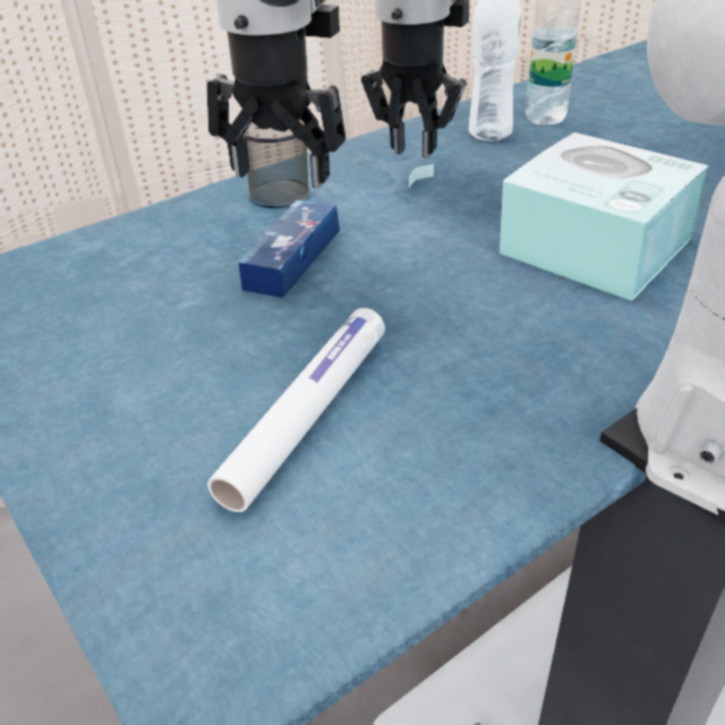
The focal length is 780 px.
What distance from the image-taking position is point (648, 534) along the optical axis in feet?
2.258

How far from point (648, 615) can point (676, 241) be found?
1.351 ft

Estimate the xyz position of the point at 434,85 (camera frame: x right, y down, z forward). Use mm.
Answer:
(88, -339, 952)

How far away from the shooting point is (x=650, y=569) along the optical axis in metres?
0.705

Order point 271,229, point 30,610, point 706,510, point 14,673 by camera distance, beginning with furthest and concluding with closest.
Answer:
point 30,610, point 14,673, point 271,229, point 706,510

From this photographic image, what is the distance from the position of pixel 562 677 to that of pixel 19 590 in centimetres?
103.1

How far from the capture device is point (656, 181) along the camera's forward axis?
83.5cm

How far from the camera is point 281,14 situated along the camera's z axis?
2.315ft

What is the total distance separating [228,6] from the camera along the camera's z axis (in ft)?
2.318

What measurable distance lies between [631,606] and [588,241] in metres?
0.371

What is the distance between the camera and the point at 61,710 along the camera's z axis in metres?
1.269

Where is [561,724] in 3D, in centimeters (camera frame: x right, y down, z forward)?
(24.5, 44.6, 95.9)

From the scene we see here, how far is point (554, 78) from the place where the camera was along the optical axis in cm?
115.4

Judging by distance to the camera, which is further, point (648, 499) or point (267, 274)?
point (267, 274)

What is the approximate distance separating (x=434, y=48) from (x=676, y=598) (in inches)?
25.74

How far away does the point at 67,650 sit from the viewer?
1.354m

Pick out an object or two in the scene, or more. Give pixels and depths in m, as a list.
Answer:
- dark blue box (281, 273): 0.838 m
- white bottle (495, 118): 1.140 m
- product box (594, 216): 0.802 m
- clear water bottle (560, 16): 1.102 m

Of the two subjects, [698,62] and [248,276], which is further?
[248,276]
